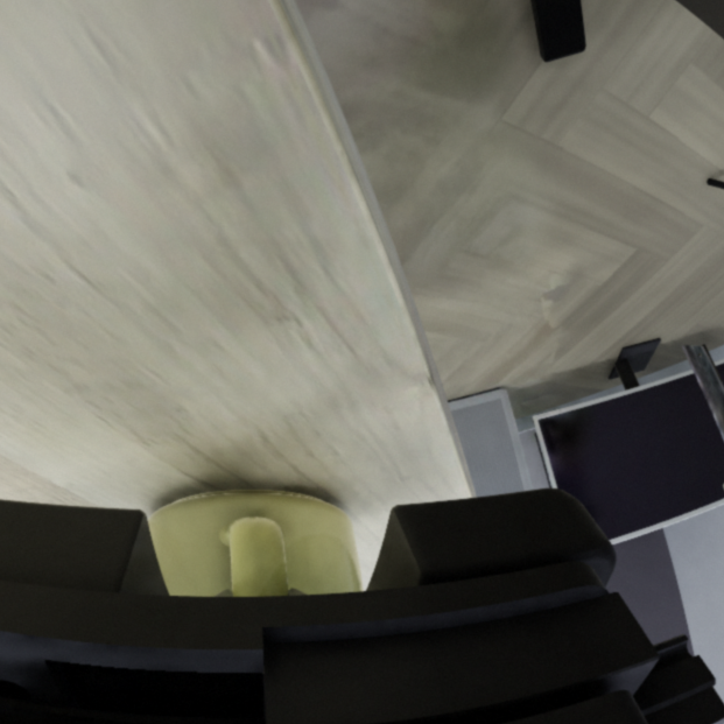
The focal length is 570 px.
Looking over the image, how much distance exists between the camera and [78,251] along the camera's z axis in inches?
3.56

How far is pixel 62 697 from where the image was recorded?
3.6 centimetres

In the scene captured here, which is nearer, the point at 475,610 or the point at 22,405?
the point at 475,610

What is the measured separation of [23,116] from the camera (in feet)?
0.21

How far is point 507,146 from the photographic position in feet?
3.07

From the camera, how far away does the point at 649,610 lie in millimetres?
1502

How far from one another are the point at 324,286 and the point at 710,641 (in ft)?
6.24

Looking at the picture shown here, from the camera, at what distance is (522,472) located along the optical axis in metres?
1.55

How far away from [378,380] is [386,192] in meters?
0.90

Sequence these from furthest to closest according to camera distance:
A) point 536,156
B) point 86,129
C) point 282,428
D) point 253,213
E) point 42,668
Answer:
point 536,156 → point 282,428 → point 253,213 → point 86,129 → point 42,668

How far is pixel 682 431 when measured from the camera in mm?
1477

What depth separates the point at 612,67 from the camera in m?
0.81

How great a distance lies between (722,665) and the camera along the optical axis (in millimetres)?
1336

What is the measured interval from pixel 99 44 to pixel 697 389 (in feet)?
5.95

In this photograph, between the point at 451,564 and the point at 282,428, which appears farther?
the point at 282,428

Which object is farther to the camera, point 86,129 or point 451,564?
point 86,129

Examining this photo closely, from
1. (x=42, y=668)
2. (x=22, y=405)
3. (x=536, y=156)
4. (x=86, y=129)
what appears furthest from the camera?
(x=536, y=156)

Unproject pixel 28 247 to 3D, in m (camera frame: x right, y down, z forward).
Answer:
(-0.059, -0.019, 0.087)

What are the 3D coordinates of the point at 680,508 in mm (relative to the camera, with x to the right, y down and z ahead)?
(880, 422, 1373)

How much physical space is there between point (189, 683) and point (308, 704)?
0.040 feet

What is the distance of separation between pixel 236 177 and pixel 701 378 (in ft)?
1.56

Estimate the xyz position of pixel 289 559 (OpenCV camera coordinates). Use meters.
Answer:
(-0.022, 0.066, 0.180)

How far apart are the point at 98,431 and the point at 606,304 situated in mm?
1486
